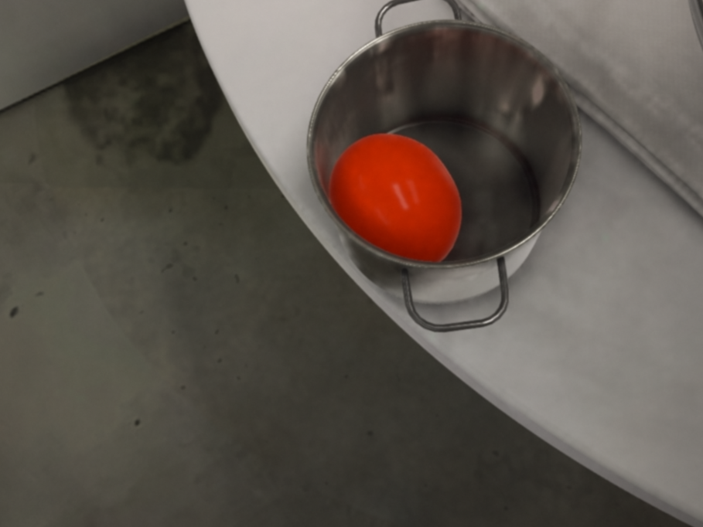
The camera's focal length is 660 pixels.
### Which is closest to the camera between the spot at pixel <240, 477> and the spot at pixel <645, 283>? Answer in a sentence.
The closer one is the spot at pixel <645, 283>.

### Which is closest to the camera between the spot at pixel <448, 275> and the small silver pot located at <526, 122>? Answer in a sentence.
The closer one is the spot at pixel <448, 275>.

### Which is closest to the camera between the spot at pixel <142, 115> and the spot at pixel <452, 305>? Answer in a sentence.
The closer one is the spot at pixel <452, 305>.

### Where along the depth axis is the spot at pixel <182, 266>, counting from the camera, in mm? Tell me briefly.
Roughly 1044 mm.

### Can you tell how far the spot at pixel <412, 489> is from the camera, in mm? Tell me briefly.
Maybe 923 mm.

